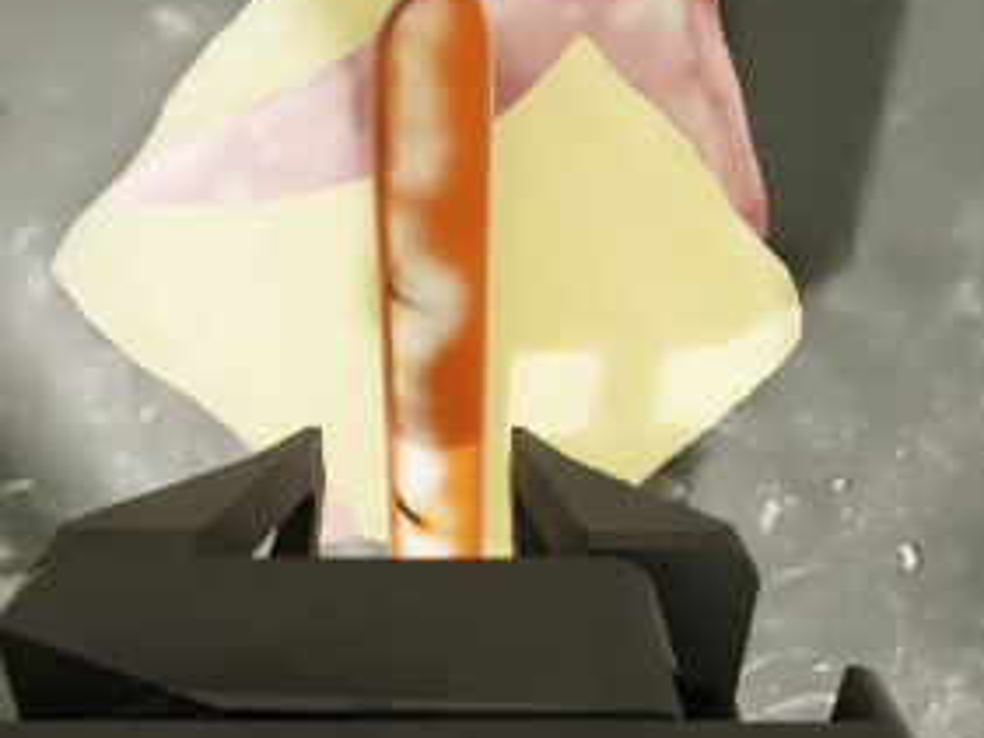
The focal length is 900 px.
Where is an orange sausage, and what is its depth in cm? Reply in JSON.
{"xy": [421, 176], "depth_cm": 16.5}
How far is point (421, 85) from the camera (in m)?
0.156
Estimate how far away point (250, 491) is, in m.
0.124
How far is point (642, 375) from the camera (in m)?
0.225
